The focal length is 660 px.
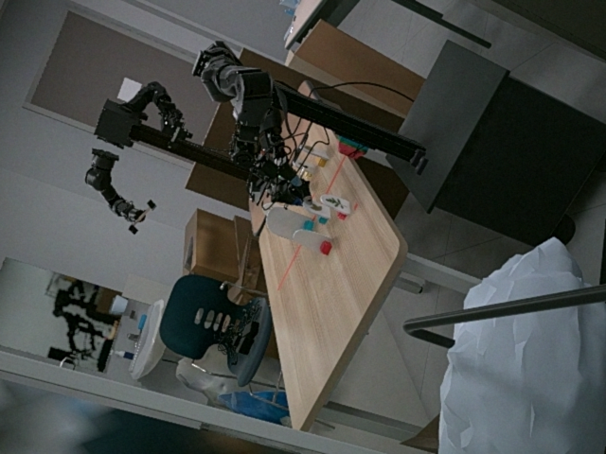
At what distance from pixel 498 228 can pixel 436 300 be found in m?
0.80

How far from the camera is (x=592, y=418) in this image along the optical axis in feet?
3.44

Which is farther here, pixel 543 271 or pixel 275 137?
pixel 275 137

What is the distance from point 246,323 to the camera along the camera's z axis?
3.45 meters

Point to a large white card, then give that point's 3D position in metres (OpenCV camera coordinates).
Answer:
(281, 228), at (-0.070, 0.005, 2.187)

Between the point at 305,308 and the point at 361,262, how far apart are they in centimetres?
34.2

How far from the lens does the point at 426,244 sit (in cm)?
303.6

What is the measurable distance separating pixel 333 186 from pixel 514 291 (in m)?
1.10

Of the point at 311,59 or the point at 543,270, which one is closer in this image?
the point at 543,270

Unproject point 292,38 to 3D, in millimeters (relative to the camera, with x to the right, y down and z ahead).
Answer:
(-54, -945, 3324)

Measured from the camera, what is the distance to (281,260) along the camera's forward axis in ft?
7.85

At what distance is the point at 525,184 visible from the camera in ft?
6.57

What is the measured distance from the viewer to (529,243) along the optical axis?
2101 mm

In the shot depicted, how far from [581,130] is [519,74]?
0.92 metres

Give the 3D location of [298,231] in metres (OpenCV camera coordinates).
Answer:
(-0.013, 0.013, 1.952)

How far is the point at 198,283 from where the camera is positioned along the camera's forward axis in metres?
3.53

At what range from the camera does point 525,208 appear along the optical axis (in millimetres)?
2038

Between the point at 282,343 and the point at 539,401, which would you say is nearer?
the point at 539,401
